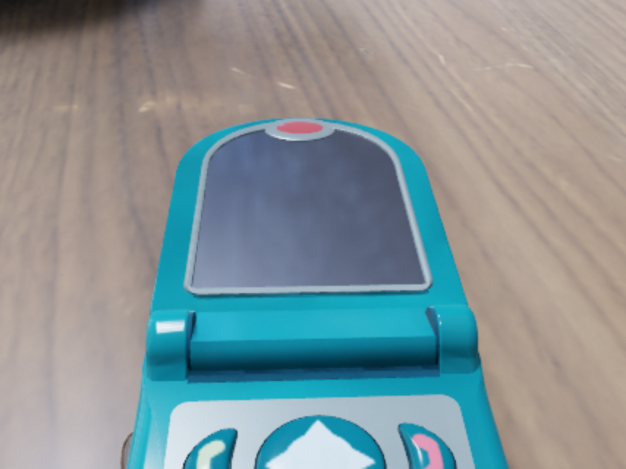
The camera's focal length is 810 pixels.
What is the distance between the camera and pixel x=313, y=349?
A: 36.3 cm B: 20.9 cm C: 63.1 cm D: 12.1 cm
D
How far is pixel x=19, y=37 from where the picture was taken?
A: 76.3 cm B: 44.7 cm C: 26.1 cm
C
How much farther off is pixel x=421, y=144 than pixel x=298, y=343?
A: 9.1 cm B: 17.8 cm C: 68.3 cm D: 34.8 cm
A
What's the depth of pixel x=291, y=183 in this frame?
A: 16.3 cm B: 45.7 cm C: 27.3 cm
A
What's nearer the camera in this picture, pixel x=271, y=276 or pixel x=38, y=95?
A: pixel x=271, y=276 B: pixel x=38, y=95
A
